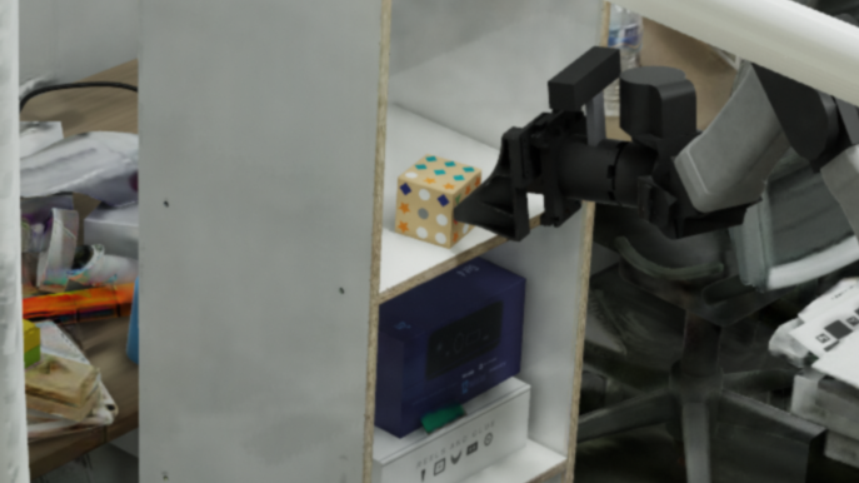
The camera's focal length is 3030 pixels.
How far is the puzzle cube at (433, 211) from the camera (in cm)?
281.9
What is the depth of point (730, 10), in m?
1.420
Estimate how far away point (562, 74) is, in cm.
260.2
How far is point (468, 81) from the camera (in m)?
2.897
